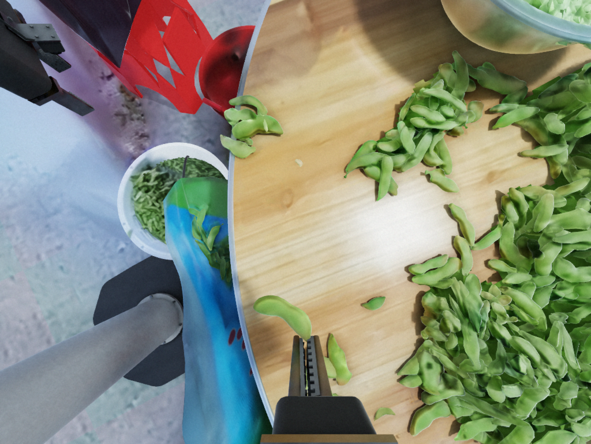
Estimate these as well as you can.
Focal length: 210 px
(1) Give the depth of the pod at (279, 306) relative to the camera.
A) 12.0 cm
B) 25.3 cm
Solution: A)
(2) I need to know: is pixel (197, 277) over 15 cm from the camera?
A) Yes
B) No
Solution: A)
(3) Give me the range from the camera to pixel (33, 33).
A) 27.5 cm
B) 13.4 cm
Solution: A)
(4) Work out how far pixel (412, 96) is from the camera's viewpoint.
A) 45.7 cm
B) 22.0 cm
C) 95.1 cm
Solution: B)
(5) Tell me the distance from the camera to pixel (63, 404).
A) 44.0 cm
B) 27.3 cm
Solution: A)
(6) What depth would a depth sensor at the camera report for pixel (453, 355)?
A) 93.3 cm
B) 20.3 cm
C) 43.5 cm
Solution: B)
(7) What depth would a depth sensor at the camera report for pixel (431, 152)?
A) 13.6 cm
B) 21.7 cm
Solution: B)
